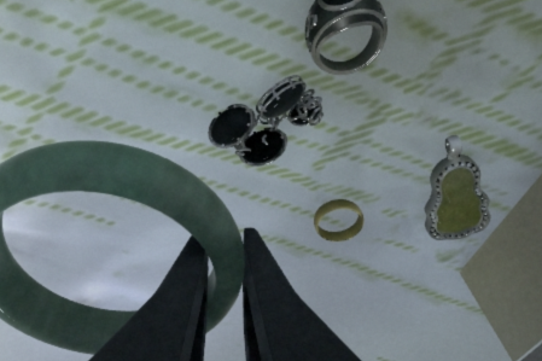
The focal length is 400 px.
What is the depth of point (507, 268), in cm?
17.4
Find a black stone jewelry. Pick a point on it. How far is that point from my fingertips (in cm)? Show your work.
Where the fingertips would meet: pixel (225, 244), depth ≈ 11.1 cm
Black stone jewelry: pixel (229, 130), depth ≈ 14.7 cm
Ahead = object depth − fingertip depth = 14.7 − 11.1 = 3.6 cm
Right of the fingertips ≈ 0.2 cm
Down from the fingertips ≈ -3.4 cm
Distance = √(ahead² + right² + down²) = √(3.6² + 0.2² + (-3.4)²) = 5.0 cm
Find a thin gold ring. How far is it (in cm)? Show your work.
Pixel: (331, 234)
Edges: (314, 220), (363, 220)
Size in pixels = 363 − 314 = 49 px
Physical size ≈ 2.2 cm
Distance from the camera = focal length × physical size / size in pixels = 400 × 2.2 / 49 = 18.0 cm
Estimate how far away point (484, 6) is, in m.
0.130
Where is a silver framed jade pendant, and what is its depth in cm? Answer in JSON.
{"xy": [455, 186], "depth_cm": 16.4}
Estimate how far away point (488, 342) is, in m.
0.233
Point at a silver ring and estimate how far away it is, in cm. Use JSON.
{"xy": [332, 10], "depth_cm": 11.7}
